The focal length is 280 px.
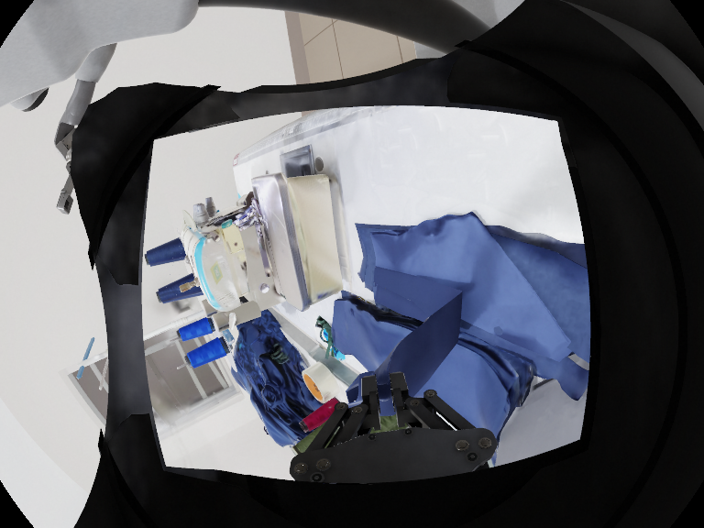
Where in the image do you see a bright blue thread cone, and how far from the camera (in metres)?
[218,346], 0.622 metres

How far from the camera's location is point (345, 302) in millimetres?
502

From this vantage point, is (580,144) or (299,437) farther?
(299,437)

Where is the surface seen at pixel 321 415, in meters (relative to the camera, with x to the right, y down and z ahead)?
(-0.075, 0.371, 0.626)

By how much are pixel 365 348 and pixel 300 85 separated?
500mm

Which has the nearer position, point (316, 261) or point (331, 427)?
point (331, 427)

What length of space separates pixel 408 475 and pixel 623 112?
122 millimetres

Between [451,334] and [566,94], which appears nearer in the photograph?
[566,94]

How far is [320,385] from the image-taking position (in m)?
0.59

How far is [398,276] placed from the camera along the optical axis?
0.38m

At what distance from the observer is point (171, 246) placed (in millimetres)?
728

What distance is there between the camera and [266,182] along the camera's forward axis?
40.0 cm

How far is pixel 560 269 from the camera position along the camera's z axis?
0.21m

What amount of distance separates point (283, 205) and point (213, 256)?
132mm

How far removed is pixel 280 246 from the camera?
42.7cm

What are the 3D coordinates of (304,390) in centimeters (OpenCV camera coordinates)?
(-13.2, 35.3, 73.6)

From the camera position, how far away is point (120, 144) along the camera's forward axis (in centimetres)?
1.2

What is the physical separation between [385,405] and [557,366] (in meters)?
0.18
